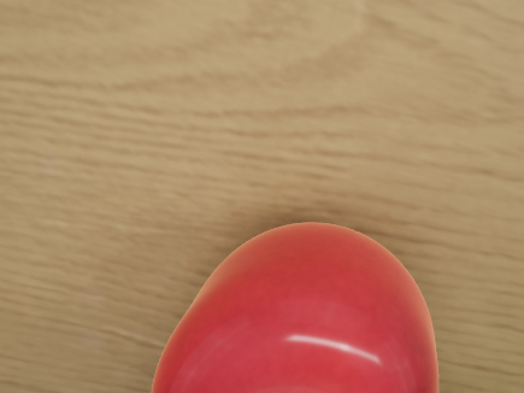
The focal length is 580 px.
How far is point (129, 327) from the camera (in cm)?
19.9
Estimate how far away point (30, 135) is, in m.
0.180
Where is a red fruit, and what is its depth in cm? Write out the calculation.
Pixel: (328, 316)
Edges: (156, 368), (438, 368)
Size in the image = 438 - 156 = 282 px
True size ≈ 6.5 cm
Distance from the camera = focal length × true size / size in the image = 580 × 6.5 / 282 = 13.4 cm
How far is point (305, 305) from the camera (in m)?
0.127
